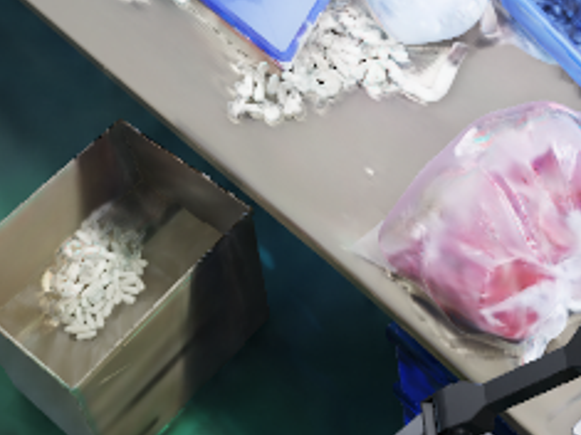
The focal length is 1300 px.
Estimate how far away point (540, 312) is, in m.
2.012
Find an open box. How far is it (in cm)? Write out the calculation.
Pixel: (45, 221)
Opposite edges: (17, 388), (215, 183)
Size in the image = √((215 − 17)² + (388 − 183)²) = 285 px
True size ≈ 62.7 cm
Depth = focal length × true size ÷ size in the image = 1300 × 62.7 ÷ 285 = 286.0 cm
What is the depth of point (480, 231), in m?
2.022
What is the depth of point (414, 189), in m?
2.137
